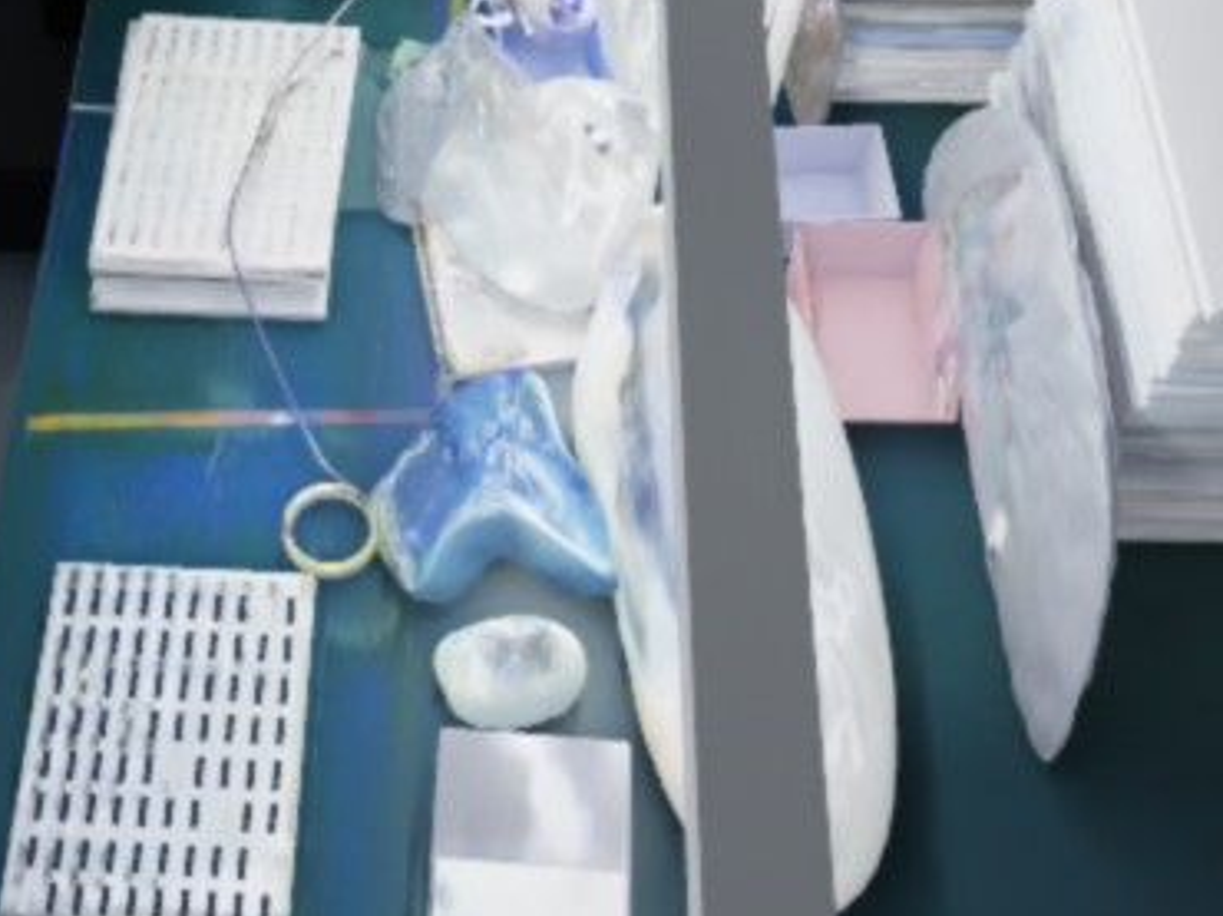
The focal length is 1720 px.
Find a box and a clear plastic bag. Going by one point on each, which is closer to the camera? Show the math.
Box: at (527, 904), depth ≈ 127.4 cm
Clear plastic bag: at (520, 153), depth ≈ 163.8 cm
Comparison: 127.4 < 163.8
Closer to the camera: box
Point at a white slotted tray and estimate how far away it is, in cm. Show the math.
Pixel: (120, 858)
Opposite edges: (26, 749), (300, 771)
Size in pixels = √((300 - 26)² + (771 - 749)²) = 275 px
Physical size ≈ 22.6 cm
Distance = focal length · physical size / size in pixels = 1720 · 22.6 / 275 = 141.4 cm
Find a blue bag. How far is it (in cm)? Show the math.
Pixel: (464, 500)
Opposite edges: (373, 490), (587, 481)
Size in pixels = √((587 - 373)² + (490 - 481)²) = 214 px
Physical size ≈ 18.9 cm
Distance = focal length · physical size / size in pixels = 1720 · 18.9 / 214 = 151.9 cm
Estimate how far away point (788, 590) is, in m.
0.79
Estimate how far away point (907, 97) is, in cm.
177.2
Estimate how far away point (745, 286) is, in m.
0.88
